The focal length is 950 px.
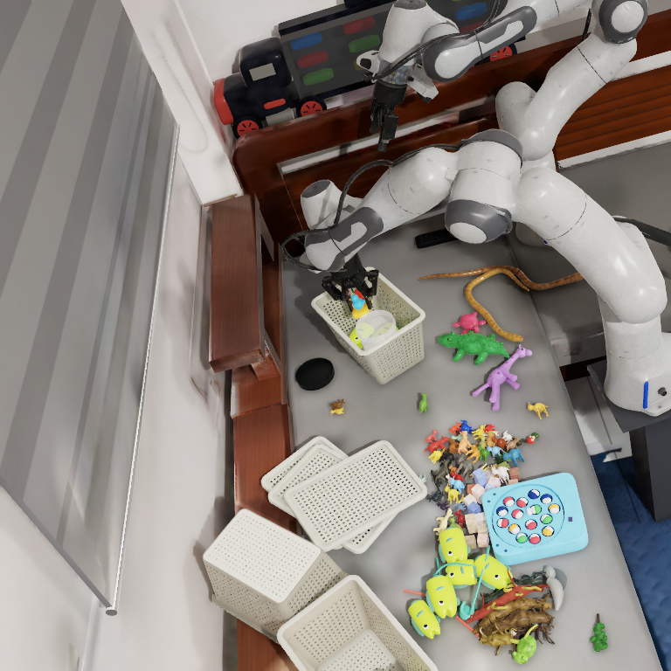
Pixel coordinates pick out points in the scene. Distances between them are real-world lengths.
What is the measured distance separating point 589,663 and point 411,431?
656 mm

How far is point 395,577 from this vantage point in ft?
6.096

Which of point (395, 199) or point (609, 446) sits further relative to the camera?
point (609, 446)

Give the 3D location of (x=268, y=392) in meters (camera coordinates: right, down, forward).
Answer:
(-0.160, 0.137, 2.278)

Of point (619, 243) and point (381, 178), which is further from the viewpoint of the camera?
point (381, 178)

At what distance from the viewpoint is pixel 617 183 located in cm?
253.0

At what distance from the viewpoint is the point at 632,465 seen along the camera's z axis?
94.42 inches

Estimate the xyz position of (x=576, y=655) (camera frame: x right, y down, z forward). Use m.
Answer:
(0.417, 0.554, 1.644)

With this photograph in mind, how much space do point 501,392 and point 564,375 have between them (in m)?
0.259

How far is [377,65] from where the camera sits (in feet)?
7.090

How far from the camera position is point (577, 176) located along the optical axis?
8.528 feet

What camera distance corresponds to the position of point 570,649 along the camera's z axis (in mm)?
1655

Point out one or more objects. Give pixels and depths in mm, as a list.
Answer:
- basket lid [345, 537]: 1907 mm
- blue fishing game [563, 521]: 1801 mm
- brown toy snake [462, 273]: 2414 mm
- rubber creature [502, 640]: 1684 mm

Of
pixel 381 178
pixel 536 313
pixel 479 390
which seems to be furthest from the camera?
pixel 536 313

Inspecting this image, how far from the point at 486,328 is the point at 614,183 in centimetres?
60.4

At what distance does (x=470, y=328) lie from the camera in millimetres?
2275

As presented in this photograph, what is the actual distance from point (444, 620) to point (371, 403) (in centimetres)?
59.3

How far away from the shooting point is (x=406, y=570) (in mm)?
1863
